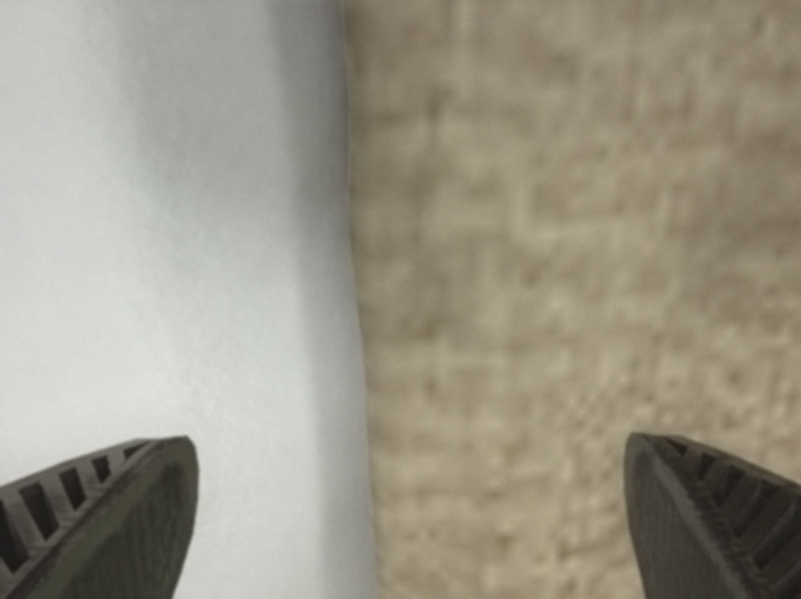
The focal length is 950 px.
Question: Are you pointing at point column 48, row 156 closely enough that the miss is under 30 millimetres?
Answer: No

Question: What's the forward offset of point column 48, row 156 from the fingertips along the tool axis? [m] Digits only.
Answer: 0.02

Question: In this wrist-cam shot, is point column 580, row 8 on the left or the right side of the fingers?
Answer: right

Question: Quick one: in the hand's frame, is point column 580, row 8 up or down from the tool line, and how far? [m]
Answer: up 0.04

